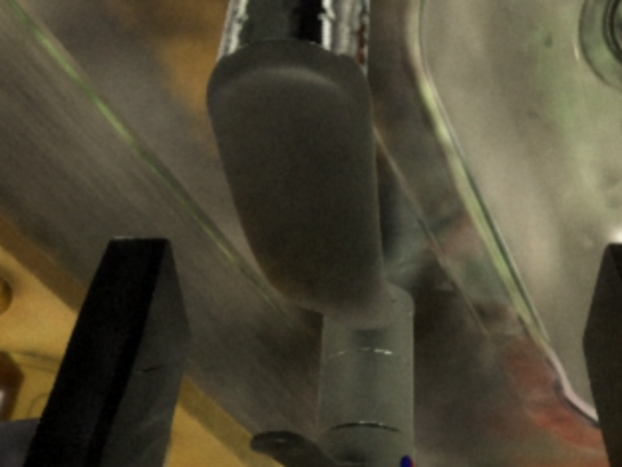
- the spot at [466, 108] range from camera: 33.6 cm
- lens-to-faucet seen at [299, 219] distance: 13.5 cm
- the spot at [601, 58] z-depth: 44.8 cm
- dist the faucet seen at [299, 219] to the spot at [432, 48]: 18.3 cm
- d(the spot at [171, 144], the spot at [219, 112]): 21.1 cm
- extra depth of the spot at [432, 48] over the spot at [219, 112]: 18.3 cm
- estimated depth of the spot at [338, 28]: 11.5 cm
